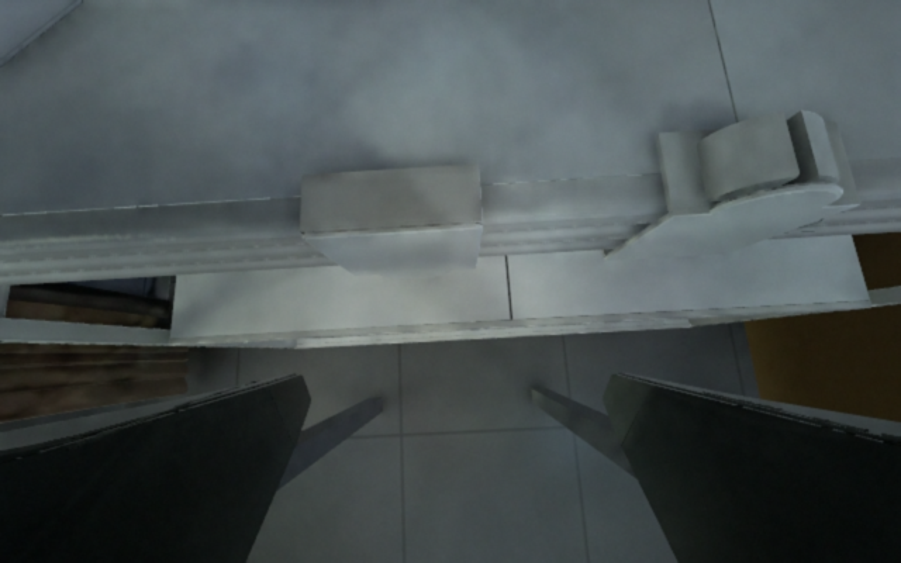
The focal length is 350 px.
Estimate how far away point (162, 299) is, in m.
1.43
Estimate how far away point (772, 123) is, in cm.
10.5
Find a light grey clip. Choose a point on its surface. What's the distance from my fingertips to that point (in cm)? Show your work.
Where the fingertips would meet: pixel (456, 368), depth: about 9.8 cm
Light grey clip: pixel (358, 209), depth: about 11.7 cm
Ahead = object depth - fingertip depth = 11.7 - 9.8 = 1.9 cm
Right of the fingertips: about -3.2 cm
Down from the fingertips: about -4.8 cm
Distance = sqrt(ahead^2 + right^2 + down^2) = sqrt(1.9^2 + (-3.2)^2 + (-4.8)^2) = 6.1 cm
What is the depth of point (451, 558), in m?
1.24
